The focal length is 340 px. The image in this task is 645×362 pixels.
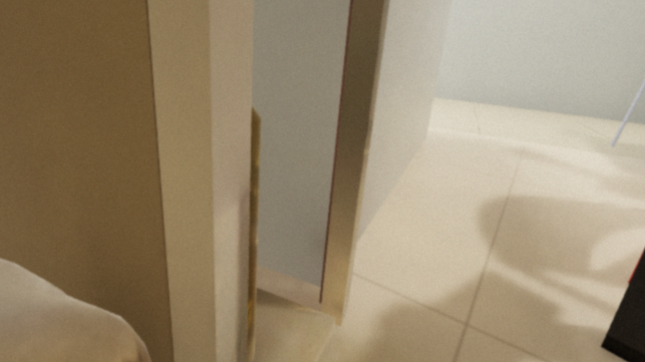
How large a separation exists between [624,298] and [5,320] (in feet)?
1.53

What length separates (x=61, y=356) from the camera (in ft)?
0.30

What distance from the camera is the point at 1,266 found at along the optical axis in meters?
0.12

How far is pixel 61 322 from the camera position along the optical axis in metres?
0.10

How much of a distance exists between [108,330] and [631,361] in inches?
18.51

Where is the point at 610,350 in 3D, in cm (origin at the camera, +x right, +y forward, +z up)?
(30.3, 36.0, -17.7)

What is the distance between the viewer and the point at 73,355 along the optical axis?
0.304 feet

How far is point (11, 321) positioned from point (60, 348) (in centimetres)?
1.6

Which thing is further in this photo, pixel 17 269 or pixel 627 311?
pixel 627 311

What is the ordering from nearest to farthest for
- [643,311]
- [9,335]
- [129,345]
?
[9,335], [129,345], [643,311]

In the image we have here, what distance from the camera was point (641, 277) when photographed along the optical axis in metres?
0.33

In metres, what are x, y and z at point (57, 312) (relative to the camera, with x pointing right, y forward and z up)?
(-0.078, 0.102, -0.038)

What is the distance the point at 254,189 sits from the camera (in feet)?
0.74

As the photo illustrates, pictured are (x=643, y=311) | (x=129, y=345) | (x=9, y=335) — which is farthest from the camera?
(x=643, y=311)

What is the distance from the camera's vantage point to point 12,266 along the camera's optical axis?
4.86 inches

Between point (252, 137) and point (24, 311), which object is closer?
point (24, 311)

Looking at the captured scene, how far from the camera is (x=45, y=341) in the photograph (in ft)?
0.30

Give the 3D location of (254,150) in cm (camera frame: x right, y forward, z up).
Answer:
(-4.4, 21.5, 2.0)

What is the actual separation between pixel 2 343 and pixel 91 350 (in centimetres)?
2.0

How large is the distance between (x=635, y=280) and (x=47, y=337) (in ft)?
1.48

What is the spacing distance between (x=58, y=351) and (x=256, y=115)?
0.15m

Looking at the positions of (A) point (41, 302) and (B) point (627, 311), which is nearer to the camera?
(A) point (41, 302)

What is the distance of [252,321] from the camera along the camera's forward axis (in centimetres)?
26.9
